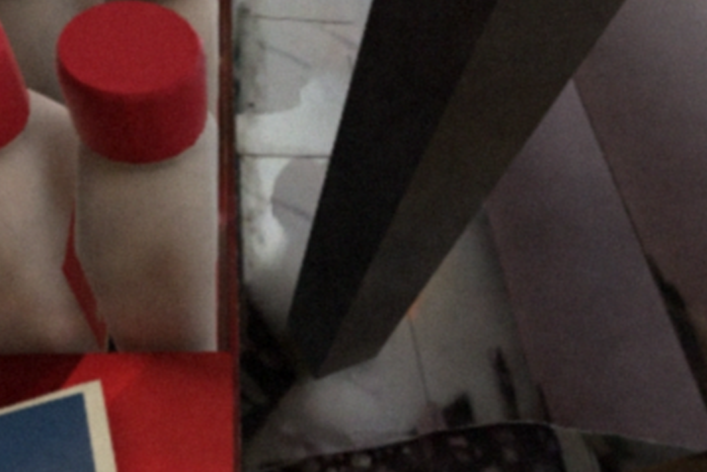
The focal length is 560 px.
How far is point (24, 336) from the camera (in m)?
0.162
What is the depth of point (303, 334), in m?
1.001
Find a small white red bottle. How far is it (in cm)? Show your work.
Pixel: (141, 202)
Edges: (75, 186), (217, 169)
Size in the image = √((217 - 75)² + (186 - 169)²) = 143 px
Real size ≈ 3.5 cm
Depth = focal length · real size / size in the image = 560 · 3.5 / 143 = 13.7 cm
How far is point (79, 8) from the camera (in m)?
0.168
